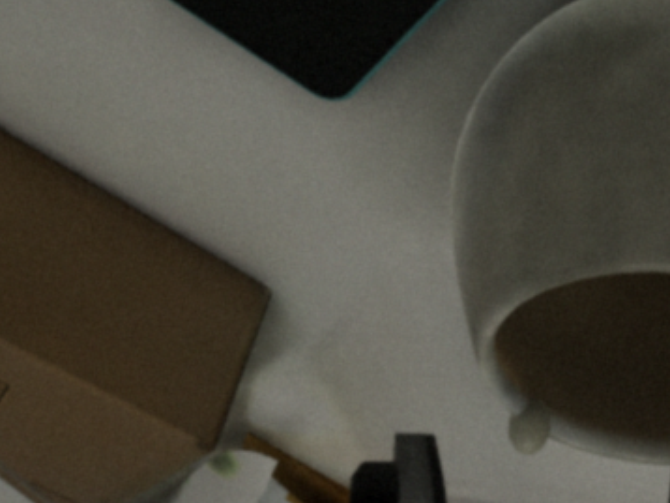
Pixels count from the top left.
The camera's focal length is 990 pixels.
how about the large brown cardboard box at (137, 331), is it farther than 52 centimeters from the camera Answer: no
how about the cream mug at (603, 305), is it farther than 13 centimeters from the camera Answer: yes
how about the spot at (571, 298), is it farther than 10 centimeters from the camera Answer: yes
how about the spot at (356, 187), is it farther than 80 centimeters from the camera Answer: no
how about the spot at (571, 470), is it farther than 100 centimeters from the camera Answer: no
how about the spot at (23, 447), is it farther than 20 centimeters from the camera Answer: yes
